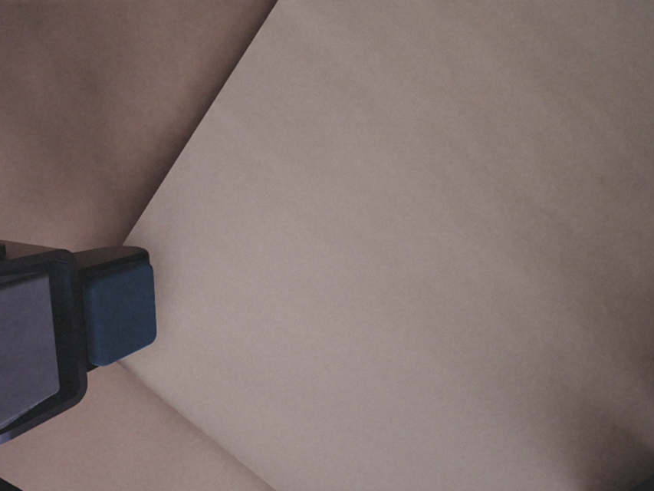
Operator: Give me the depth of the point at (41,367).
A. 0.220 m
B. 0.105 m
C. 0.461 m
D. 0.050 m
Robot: B
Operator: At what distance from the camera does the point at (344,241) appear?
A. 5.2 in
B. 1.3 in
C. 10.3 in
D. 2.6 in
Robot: A
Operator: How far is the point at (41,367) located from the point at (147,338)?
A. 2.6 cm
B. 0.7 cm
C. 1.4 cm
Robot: A
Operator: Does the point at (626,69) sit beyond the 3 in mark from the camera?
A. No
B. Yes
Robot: B
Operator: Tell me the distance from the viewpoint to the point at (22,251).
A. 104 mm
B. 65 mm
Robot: A
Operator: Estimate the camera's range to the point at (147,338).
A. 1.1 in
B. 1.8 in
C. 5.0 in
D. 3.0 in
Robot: C
